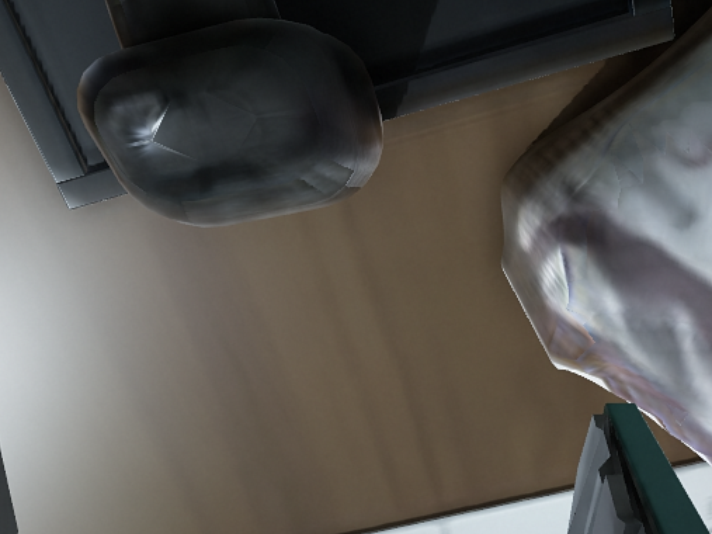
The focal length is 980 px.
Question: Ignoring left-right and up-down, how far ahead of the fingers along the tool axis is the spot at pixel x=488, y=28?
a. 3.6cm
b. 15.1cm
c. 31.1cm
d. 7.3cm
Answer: b.

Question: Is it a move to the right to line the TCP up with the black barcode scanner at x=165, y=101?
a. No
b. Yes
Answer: a.

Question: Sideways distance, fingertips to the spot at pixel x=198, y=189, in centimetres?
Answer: Left: 1.8cm

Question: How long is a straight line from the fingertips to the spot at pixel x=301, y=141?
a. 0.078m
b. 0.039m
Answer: a.

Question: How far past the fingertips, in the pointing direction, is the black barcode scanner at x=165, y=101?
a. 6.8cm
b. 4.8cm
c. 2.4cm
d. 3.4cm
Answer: a.

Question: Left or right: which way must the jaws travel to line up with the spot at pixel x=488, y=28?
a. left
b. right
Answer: b.

